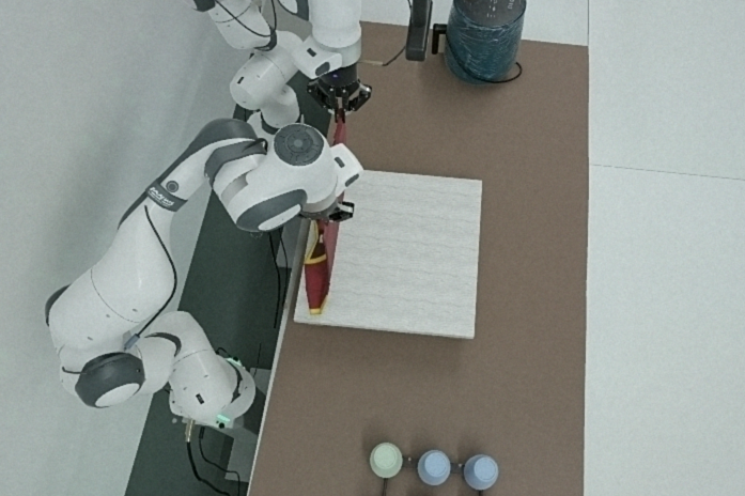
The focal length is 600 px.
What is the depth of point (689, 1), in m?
2.10
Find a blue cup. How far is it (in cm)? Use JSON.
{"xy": [429, 469], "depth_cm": 134.4}
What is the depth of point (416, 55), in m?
0.84
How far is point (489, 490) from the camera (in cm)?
145.1
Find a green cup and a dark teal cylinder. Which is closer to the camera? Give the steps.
Green cup: pixel (384, 464), depth ≈ 134.7 cm
Dark teal cylinder: pixel (478, 24), depth ≈ 169.8 cm
Compare the depths: 134.7 < 169.8
Closer to the camera: green cup
